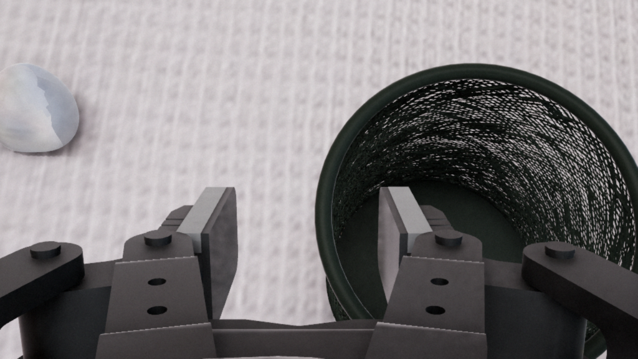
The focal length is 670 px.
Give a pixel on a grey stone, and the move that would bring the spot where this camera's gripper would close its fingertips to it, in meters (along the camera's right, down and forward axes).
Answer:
(50,103), offset (-0.102, -0.043, 0.100)

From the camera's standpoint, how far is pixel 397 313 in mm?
83

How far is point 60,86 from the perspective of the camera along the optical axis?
269mm

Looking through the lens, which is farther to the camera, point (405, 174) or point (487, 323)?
point (405, 174)

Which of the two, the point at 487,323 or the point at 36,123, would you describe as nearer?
the point at 487,323

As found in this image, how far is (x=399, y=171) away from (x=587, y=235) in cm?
7.7

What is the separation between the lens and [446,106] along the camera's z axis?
212 millimetres

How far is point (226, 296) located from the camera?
0.496 feet

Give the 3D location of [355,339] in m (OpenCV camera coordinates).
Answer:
(0.005, 0.021, 0.089)

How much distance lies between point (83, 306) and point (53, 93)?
171 millimetres

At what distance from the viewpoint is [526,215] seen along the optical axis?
25.7 centimetres

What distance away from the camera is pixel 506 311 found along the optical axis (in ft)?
0.378

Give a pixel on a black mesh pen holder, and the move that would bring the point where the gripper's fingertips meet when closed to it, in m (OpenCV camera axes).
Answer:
(341,248), offset (0.012, 0.015, 0.108)

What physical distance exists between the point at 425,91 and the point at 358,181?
0.170ft

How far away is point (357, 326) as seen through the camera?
9.4cm

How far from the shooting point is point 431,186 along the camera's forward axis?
27.8 cm

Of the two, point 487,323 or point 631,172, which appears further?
point 631,172

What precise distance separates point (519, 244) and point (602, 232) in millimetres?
71

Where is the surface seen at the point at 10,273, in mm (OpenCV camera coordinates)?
(-50, 15, 108)
